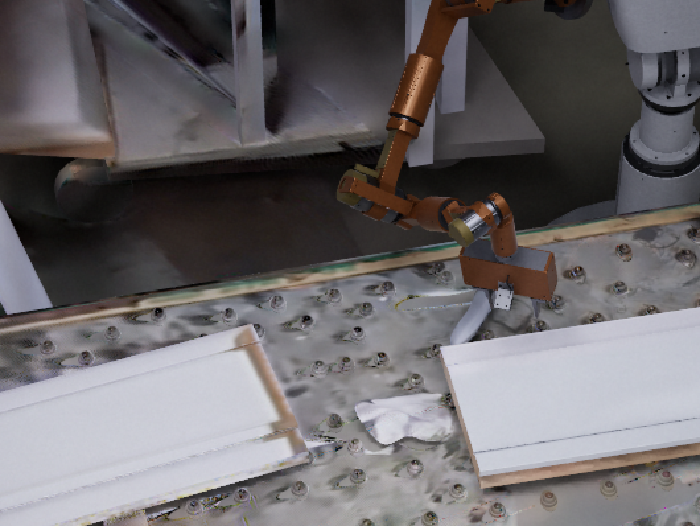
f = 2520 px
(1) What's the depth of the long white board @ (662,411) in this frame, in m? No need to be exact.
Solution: 4.2
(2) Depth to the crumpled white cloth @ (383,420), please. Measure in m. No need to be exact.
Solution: 4.3
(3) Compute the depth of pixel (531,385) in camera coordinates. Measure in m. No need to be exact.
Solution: 4.3
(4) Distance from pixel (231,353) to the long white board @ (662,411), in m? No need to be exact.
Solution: 0.7
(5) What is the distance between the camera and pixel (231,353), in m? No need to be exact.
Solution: 4.3
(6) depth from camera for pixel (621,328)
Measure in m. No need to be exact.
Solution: 4.4
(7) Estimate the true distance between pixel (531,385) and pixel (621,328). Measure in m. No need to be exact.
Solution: 0.2
